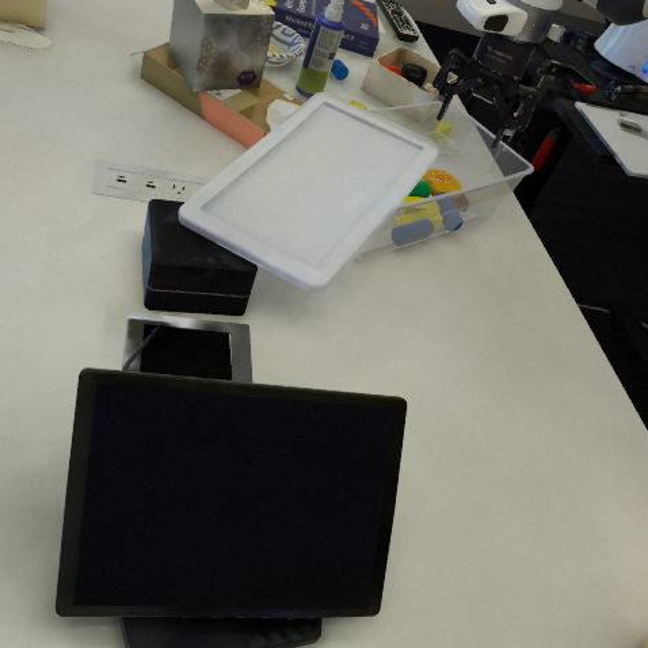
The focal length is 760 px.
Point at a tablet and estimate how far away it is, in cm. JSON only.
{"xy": [248, 559], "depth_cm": 59.1}
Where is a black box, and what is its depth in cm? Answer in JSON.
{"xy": [178, 260], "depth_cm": 82.3}
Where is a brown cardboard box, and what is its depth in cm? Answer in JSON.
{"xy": [243, 125], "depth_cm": 114.2}
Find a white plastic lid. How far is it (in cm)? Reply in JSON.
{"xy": [297, 172], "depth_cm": 95.5}
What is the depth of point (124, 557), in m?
0.559
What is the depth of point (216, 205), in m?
0.889
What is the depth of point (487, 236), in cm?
119.0
